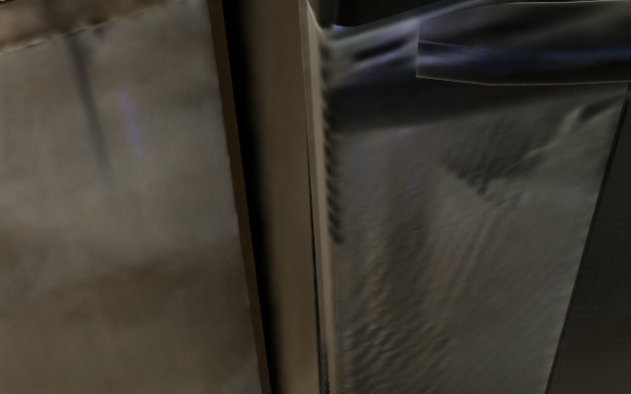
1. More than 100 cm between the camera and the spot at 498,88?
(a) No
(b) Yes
(a)
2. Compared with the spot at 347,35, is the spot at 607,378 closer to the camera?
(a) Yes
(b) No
(b)
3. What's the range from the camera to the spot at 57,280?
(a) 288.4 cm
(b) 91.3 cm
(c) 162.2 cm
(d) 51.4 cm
(b)
